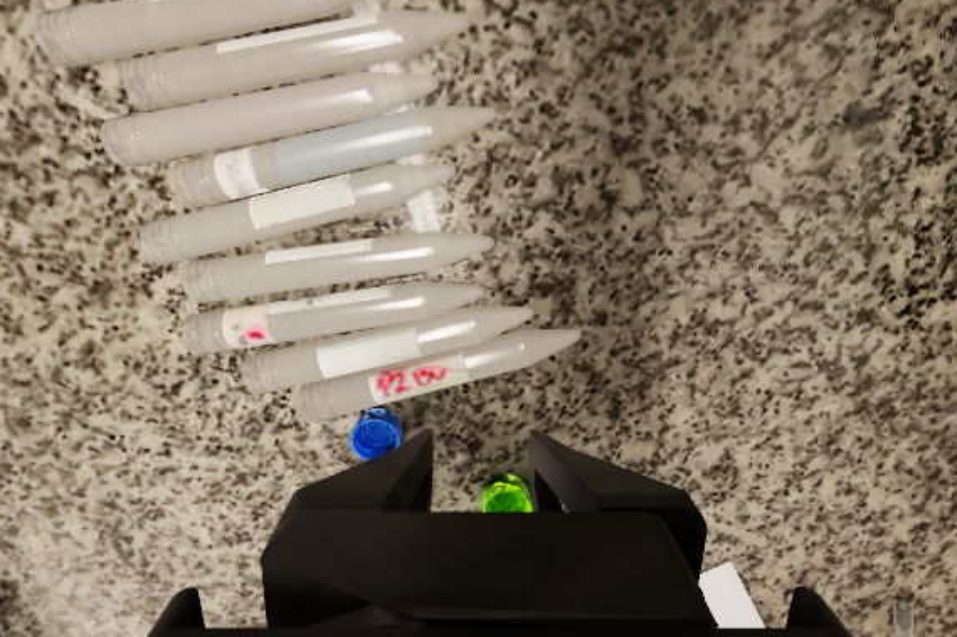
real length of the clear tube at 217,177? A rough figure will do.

5 inches

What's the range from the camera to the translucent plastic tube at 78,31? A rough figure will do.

7 inches

